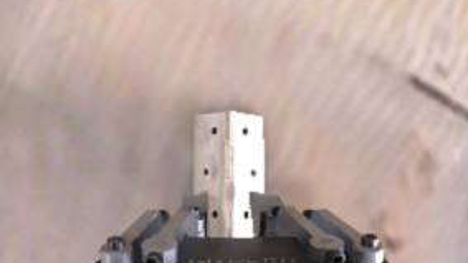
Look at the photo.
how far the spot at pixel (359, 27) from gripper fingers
Approximately 153mm.
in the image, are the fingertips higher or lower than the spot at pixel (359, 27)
Lower.
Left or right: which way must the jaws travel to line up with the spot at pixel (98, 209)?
Left.
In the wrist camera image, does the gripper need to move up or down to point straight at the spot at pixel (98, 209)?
Down.
